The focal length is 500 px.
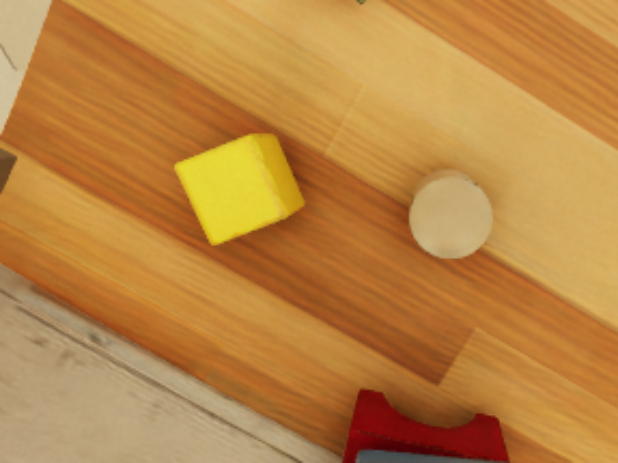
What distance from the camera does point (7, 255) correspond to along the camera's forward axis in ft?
0.757

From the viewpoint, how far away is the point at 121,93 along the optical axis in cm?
20.6

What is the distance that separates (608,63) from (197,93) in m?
0.154

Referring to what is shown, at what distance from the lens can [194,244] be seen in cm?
21.2

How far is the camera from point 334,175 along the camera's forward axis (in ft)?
0.636

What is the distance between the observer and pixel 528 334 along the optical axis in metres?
0.189

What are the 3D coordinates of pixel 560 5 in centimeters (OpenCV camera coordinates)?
(9.1, -8.3, 16.2)

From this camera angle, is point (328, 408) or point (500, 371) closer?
point (500, 371)

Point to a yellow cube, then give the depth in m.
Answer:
(259, 177), 0.170 m

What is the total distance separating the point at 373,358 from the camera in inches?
8.09

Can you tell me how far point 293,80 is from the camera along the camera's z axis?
190 millimetres

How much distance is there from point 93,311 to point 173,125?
83mm

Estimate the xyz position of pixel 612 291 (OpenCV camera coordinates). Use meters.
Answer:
(0.122, 0.024, 0.177)

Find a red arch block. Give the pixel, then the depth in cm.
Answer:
[377, 431], 18.1 cm

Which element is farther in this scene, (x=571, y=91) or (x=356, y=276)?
(x=356, y=276)

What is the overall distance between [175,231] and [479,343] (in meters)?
0.129

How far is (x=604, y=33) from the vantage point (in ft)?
0.524

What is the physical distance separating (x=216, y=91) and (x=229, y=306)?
0.085 m

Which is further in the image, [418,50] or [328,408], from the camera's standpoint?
[328,408]

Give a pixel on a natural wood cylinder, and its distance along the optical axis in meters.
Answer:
[444,227], 0.159 meters
